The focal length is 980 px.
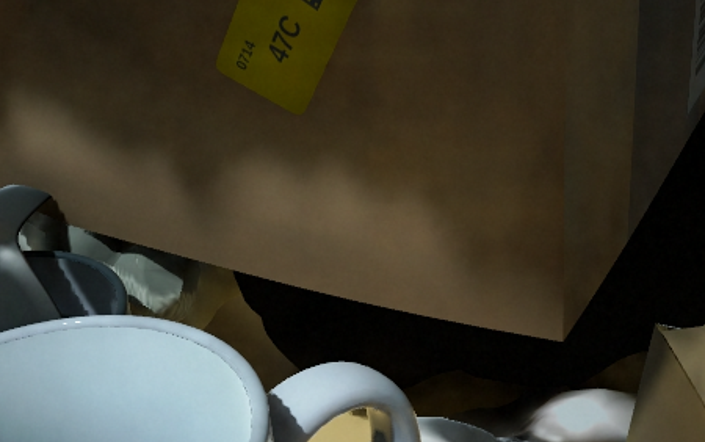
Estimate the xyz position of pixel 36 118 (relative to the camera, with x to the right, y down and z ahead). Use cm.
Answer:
(-10.1, -3.3, 31.2)

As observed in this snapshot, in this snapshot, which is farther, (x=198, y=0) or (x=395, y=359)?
(x=395, y=359)

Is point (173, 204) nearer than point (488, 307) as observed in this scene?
No

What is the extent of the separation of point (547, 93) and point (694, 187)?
0.137 metres

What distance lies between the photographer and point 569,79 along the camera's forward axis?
21.3cm

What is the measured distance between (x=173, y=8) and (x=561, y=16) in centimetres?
10.5

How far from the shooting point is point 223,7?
24.7cm

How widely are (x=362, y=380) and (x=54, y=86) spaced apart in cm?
14.4

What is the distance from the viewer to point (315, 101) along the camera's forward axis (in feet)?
0.813

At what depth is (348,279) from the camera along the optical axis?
0.276 m

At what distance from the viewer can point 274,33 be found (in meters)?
0.242

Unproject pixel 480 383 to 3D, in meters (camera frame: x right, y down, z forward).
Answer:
(0.051, 0.065, 0.390)

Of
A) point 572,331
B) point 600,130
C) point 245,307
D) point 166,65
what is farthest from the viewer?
point 245,307

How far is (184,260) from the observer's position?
33.5 centimetres

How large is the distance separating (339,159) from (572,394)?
0.146 metres

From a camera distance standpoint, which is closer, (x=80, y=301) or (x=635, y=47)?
(x=635, y=47)

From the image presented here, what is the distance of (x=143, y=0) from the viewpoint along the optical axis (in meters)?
0.260

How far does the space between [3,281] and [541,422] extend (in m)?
0.179

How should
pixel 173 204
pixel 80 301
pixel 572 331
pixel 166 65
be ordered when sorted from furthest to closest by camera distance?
1. pixel 572 331
2. pixel 80 301
3. pixel 173 204
4. pixel 166 65

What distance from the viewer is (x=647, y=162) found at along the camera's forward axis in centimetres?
28.3

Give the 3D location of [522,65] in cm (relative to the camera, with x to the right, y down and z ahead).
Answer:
(3.7, -3.4, 21.4)

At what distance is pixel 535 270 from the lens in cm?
24.2
